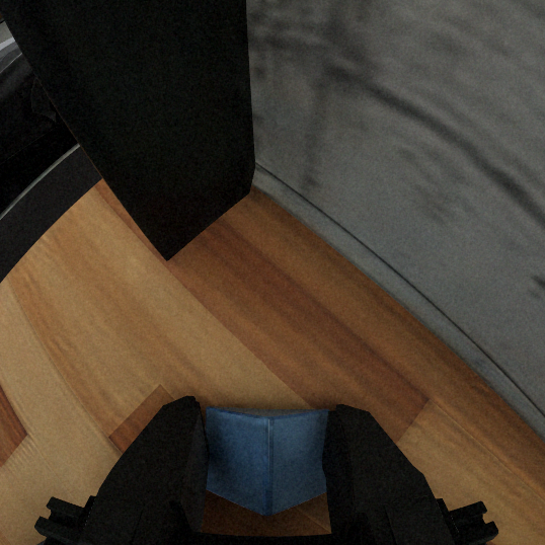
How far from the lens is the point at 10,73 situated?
146mm

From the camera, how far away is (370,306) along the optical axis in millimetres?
105

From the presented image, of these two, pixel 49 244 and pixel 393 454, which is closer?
pixel 393 454

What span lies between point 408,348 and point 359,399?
25 millimetres

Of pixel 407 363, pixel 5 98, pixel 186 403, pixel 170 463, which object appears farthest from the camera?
pixel 5 98

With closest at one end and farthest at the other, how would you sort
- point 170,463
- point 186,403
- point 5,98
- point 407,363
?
point 170,463 < point 186,403 < point 407,363 < point 5,98

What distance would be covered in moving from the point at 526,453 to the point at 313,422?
98mm

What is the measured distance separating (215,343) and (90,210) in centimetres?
8.1

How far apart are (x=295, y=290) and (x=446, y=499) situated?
0.10 m

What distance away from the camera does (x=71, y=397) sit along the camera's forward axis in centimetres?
9.2

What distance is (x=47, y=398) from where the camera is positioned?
0.299ft

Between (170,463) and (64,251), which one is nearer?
(170,463)

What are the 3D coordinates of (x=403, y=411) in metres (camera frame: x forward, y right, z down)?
(0.093, 0.045, 0.047)

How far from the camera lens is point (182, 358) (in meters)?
0.10

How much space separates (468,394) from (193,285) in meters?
0.11

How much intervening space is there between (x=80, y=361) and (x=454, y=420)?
0.452 feet

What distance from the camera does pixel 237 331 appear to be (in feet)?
0.34

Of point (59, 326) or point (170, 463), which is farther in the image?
point (59, 326)

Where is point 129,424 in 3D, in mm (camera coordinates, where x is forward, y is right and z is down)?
(90, -49, 52)

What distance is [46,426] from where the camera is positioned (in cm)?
8.7

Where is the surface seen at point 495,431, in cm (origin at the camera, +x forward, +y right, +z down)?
(8.8, 8.6, 6.1)

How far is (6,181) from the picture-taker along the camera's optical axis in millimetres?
181

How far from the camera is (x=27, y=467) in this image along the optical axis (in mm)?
80
